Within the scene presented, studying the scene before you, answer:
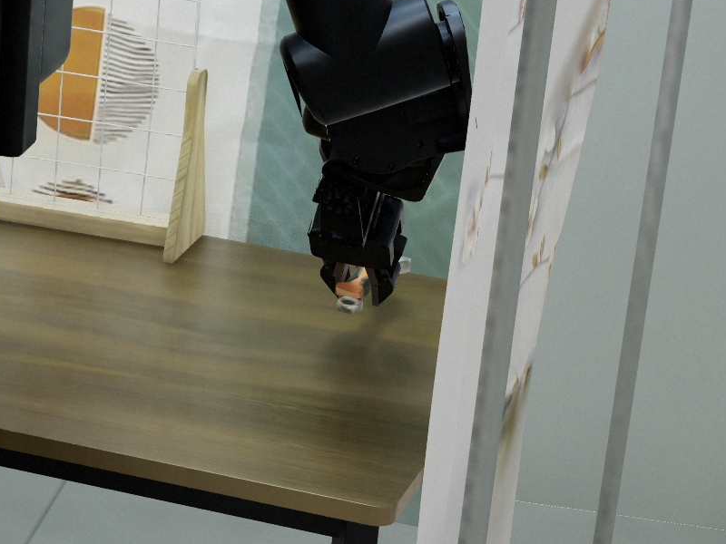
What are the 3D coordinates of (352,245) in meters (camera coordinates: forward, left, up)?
(2.122, 0.010, 0.025)

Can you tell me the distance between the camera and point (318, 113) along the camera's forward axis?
1742 millimetres

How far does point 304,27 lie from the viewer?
5.675ft

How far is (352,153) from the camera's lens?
1.827m

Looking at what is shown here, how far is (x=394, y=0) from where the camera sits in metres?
1.747

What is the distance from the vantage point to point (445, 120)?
1.830 m

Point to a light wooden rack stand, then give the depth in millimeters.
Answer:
(170, 235), 2454 millimeters

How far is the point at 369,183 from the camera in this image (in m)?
2.043

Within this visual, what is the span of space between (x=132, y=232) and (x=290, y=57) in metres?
0.801

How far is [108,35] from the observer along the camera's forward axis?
246.9 cm

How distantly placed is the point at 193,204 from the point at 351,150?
2.295ft

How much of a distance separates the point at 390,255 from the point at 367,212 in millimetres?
55

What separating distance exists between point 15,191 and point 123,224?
0.470ft

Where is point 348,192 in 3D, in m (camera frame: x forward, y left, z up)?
(2.055, 0.013, 0.070)

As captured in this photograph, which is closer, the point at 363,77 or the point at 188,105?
the point at 363,77

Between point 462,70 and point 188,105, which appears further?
point 188,105

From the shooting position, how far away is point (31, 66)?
1.821 meters
